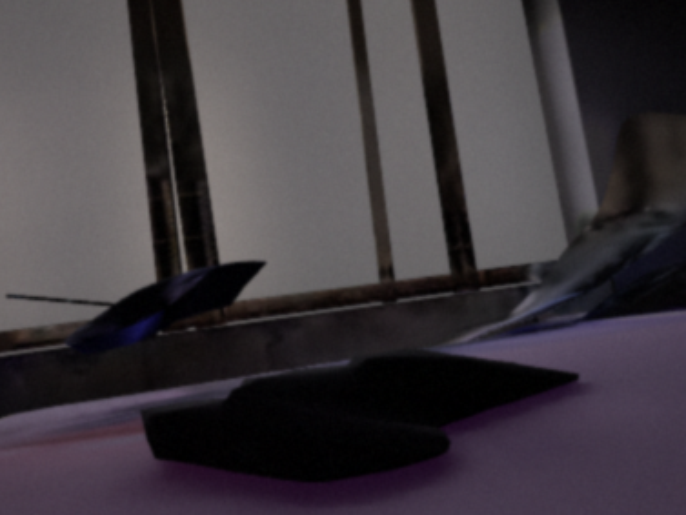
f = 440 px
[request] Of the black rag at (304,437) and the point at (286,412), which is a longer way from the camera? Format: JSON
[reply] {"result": "point at (286,412)"}
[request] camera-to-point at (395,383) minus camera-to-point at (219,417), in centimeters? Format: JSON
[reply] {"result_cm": 2.6}
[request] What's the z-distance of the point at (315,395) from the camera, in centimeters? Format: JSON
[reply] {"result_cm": 14.8}
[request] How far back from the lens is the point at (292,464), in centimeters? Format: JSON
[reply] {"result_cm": 10.5}
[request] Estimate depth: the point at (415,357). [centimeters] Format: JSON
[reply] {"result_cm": 17.8}
